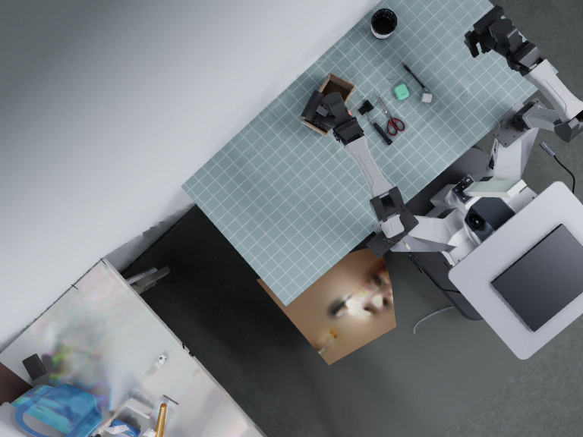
Prompt: Please determine how far apart the point at (335, 419) and the laptop computer seen at (527, 282) are. Don't use digits.
Response: one hundred thirty-three centimetres

Prompt: Work out how far the laptop computer seen at (527, 282) is from the camera's viewpoint. Don't use digits.
Response: two hundred sixteen centimetres

Prompt: Kindly provide the distance between the point at (559, 258) and the black mesh pen holder seen at (380, 29). Don't use digits.
Response: one hundred two centimetres

Prompt: what is distance of the point at (308, 323) to the camera
Don't use digits.
Response: two hundred fifty-six centimetres

Prompt: The point at (227, 345) is how far from the camera? Don't use digits.
Response: three hundred seven centimetres

Prompt: What's the as-the-crow-flies distance from the point at (227, 345) to the point at (150, 48)? Don't use digits.
Response: two hundred twenty-five centimetres

Prompt: what is distance of the black mesh pen holder seen at (380, 29) to the camera
Don't use digits.
Response: two hundred twenty-two centimetres

Prompt: In this picture, how far from the camera is the point at (398, 55)? Don't use digits.
Response: two hundred twenty-three centimetres

